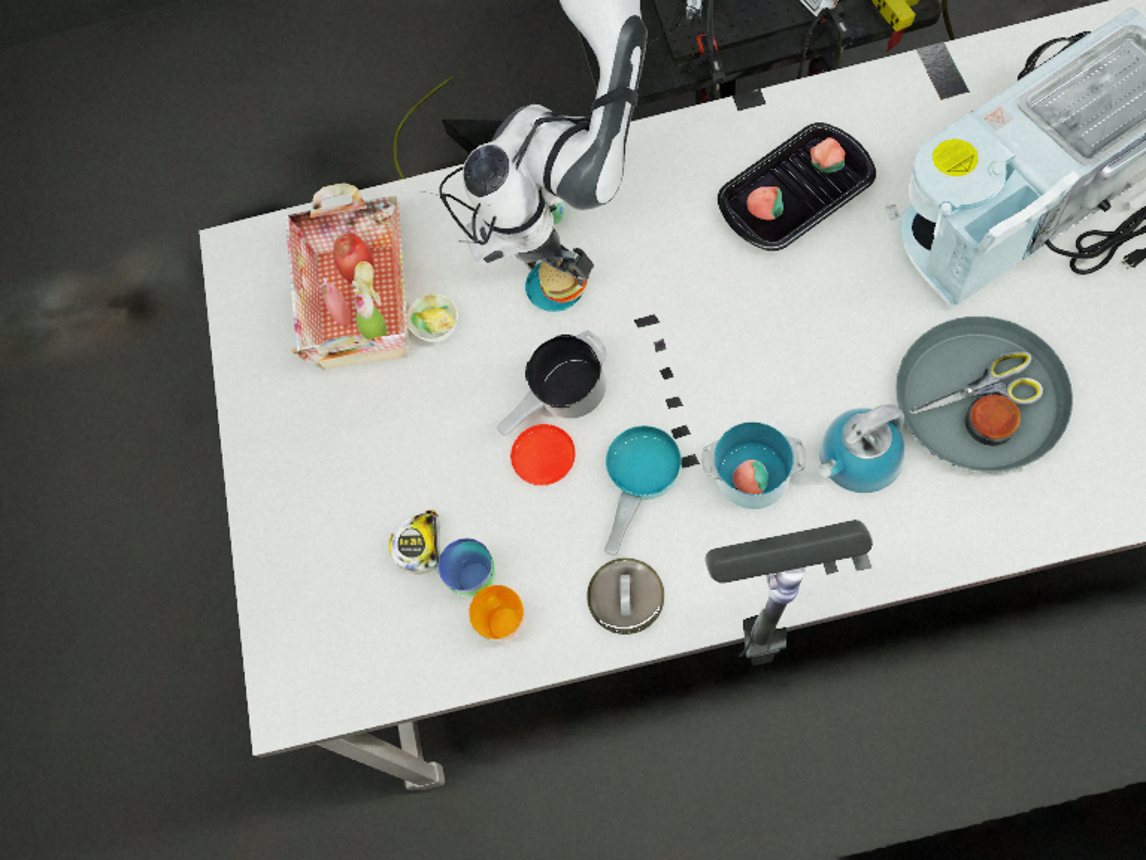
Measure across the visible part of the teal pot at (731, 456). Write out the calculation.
Actual size ≈ 12.1 cm
Endpoints: (725, 431), (785, 491)
Size in pixels = sqrt((785 - 725)^2 + (491 - 431)^2) = 85 px
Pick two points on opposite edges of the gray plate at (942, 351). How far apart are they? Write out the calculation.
Actual size ≈ 24.9 cm
Endpoints: (897, 394), (1072, 394)
Size in pixels = 1072 - 897 = 175 px
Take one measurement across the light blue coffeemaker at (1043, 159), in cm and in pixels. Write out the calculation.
Actual size ≈ 23.9 cm
Endpoints: (992, 98), (1090, 215)
Size in pixels = sqrt((1090 - 992)^2 + (215 - 98)^2) = 153 px
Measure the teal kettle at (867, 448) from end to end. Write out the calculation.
Actual size ≈ 12.2 cm
Endpoints: (819, 448), (905, 448)
Size in pixels = 905 - 819 = 86 px
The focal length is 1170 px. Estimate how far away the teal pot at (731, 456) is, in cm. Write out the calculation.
Distance = focal length * actual size / size in pixels = 1170 * 12.1 / 85 = 166.6 cm
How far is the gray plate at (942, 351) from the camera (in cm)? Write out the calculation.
Distance = focal length * actual size / size in pixels = 1170 * 24.9 / 175 = 166.5 cm
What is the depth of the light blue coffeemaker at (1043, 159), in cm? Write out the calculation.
Distance = focal length * actual size / size in pixels = 1170 * 23.9 / 153 = 182.8 cm
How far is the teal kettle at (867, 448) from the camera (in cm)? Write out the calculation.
Distance = focal length * actual size / size in pixels = 1170 * 12.2 / 86 = 166.0 cm
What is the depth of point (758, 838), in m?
2.28
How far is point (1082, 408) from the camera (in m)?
1.74
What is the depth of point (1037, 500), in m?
1.69
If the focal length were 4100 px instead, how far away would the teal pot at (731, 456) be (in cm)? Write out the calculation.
Distance = focal length * actual size / size in pixels = 4100 * 12.1 / 85 = 583.6 cm
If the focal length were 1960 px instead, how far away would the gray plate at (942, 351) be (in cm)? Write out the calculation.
Distance = focal length * actual size / size in pixels = 1960 * 24.9 / 175 = 278.9 cm
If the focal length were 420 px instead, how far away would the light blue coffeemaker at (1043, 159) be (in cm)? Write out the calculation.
Distance = focal length * actual size / size in pixels = 420 * 23.9 / 153 = 65.6 cm
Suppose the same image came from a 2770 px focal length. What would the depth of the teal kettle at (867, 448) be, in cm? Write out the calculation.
Distance = focal length * actual size / size in pixels = 2770 * 12.2 / 86 = 393.0 cm
